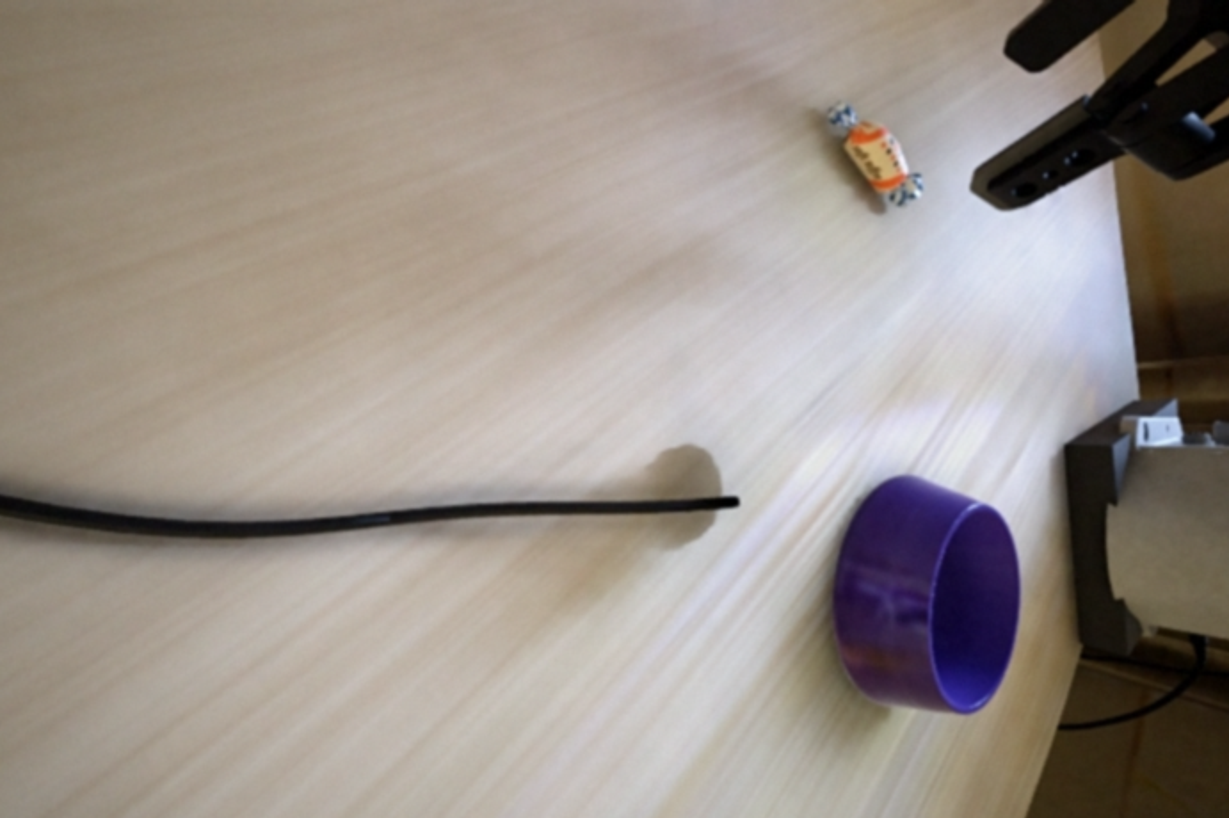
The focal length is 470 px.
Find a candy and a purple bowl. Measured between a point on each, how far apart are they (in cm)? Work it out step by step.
Candy: at (874, 152), depth ≈ 22.6 cm
Purple bowl: at (891, 591), depth ≈ 21.0 cm
Offset across the image ≈ 20.5 cm
Depth offset = 22.6 − 21.0 = 1.6 cm
Distance = √(offset across the image² + depth offset²) = √(20.5² + 1.6²) = 20.6 cm
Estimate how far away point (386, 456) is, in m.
0.13
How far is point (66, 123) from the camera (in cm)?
9.8
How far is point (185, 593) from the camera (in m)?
0.11
